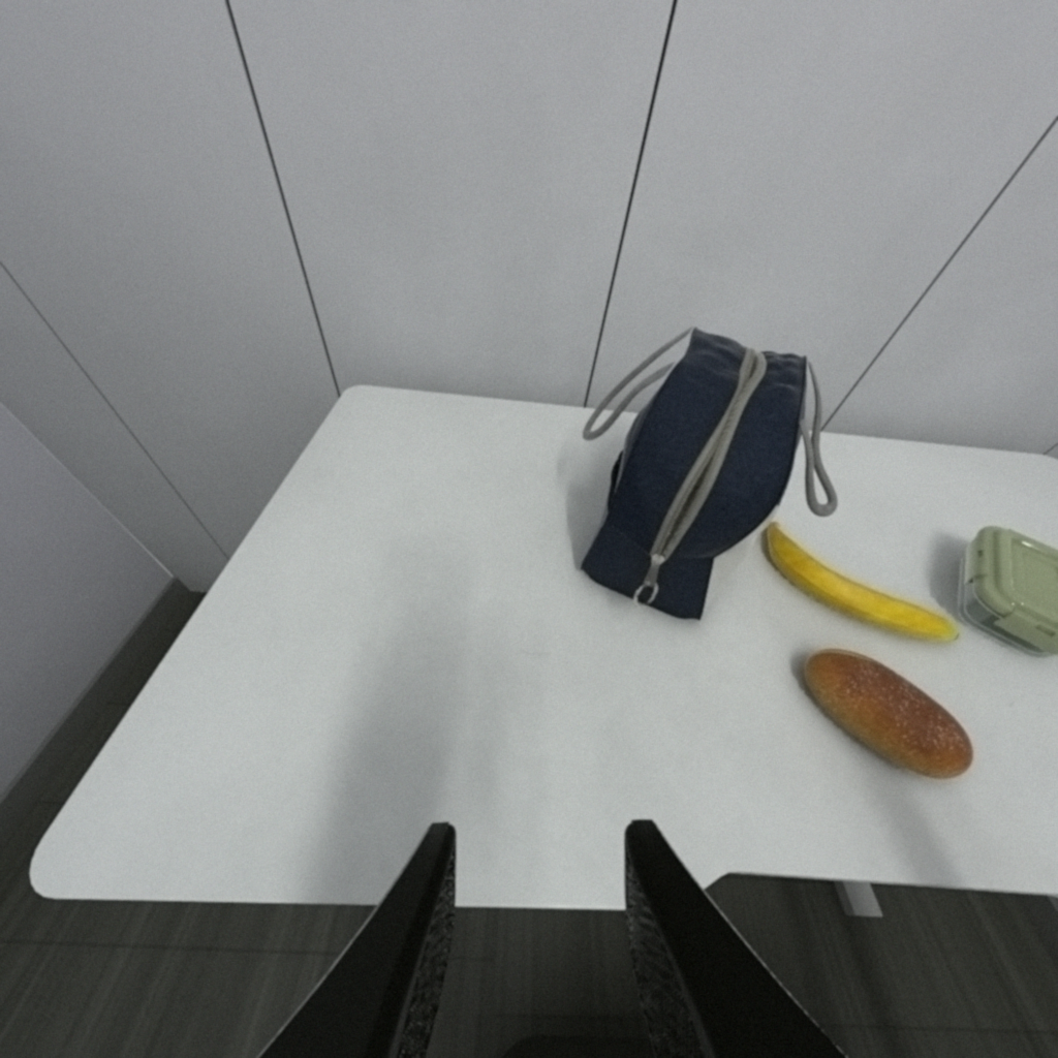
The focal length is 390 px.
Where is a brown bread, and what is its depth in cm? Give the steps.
Location: (865, 707)
Opposite edges: (866, 743), (910, 681)
Size in pixels = √((910 - 866)² + (743 - 681)²) = 76 px
True size ≈ 6.2 cm
Depth = focal length × true size / size in pixels = 390 × 6.2 / 76 = 31.8 cm
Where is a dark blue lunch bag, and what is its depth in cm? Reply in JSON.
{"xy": [721, 487], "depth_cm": 28.4}
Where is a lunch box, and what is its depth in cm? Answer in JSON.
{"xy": [967, 599], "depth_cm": 42.5}
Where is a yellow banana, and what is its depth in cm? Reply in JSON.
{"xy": [838, 590], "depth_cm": 40.7}
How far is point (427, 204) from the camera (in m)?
0.486
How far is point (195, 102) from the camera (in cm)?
42.9
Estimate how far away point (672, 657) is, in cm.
36.8
